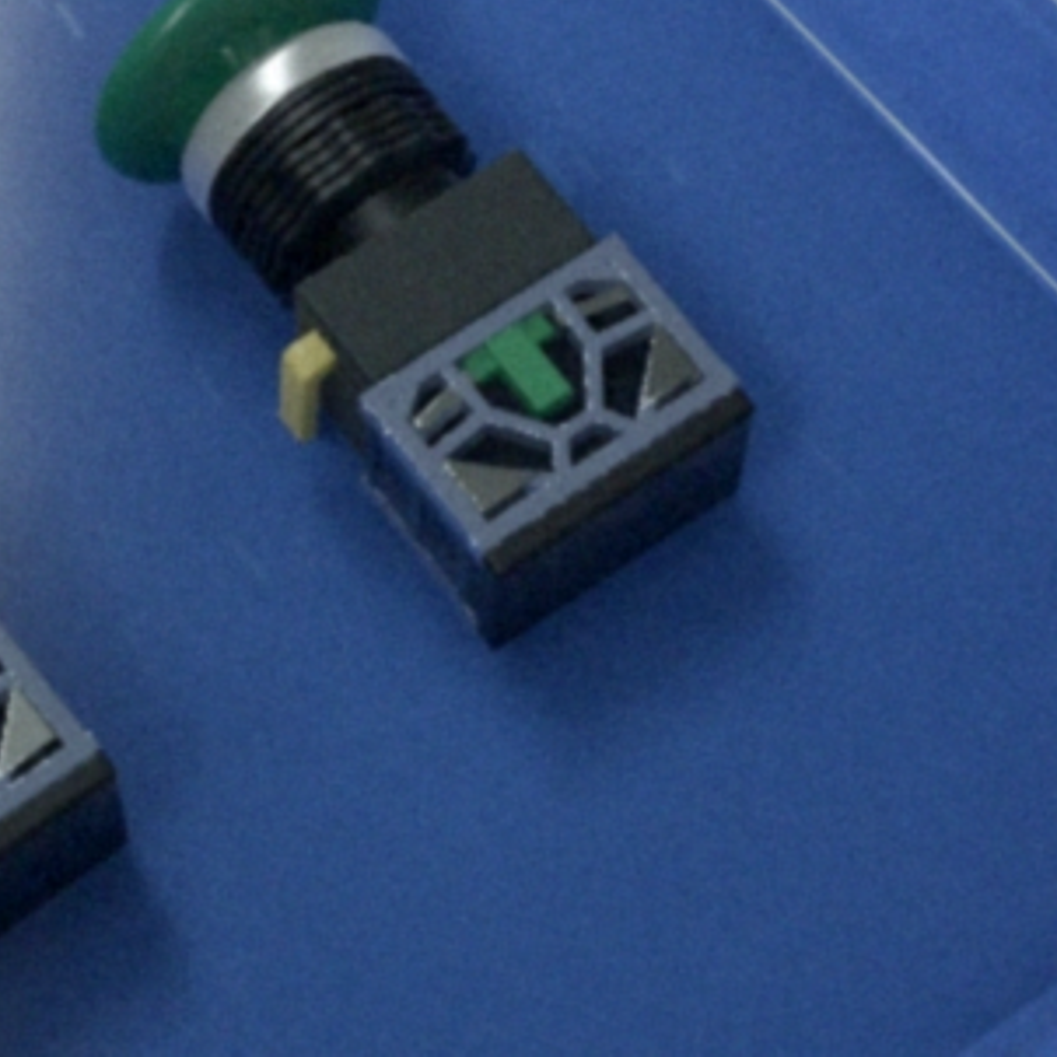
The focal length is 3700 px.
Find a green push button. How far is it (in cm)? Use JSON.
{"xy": [323, 176], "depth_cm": 41.0}
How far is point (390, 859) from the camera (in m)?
0.400
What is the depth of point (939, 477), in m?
0.421
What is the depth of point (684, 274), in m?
0.437
